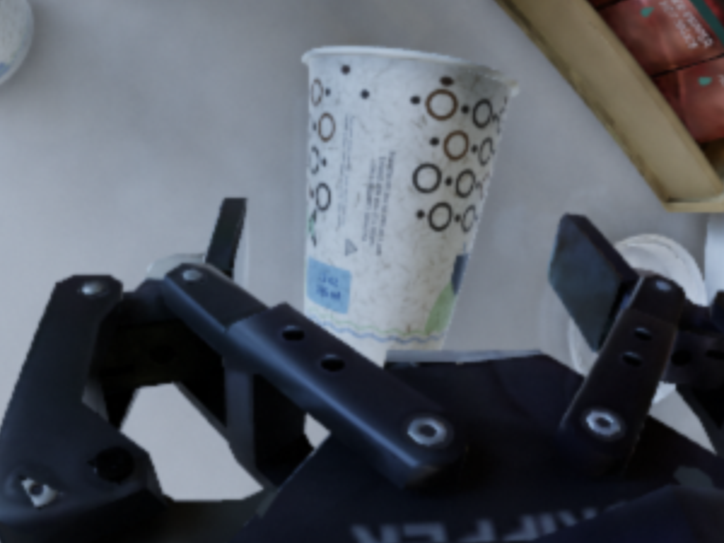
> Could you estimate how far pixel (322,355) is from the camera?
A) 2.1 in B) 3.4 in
B
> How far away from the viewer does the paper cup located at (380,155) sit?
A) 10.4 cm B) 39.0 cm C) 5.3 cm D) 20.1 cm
D
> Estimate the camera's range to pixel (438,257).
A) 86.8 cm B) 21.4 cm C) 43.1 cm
B
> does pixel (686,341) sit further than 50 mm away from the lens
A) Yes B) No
A
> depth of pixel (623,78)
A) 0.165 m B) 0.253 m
B
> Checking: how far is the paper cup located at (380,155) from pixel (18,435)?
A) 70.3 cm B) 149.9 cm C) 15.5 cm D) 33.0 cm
C
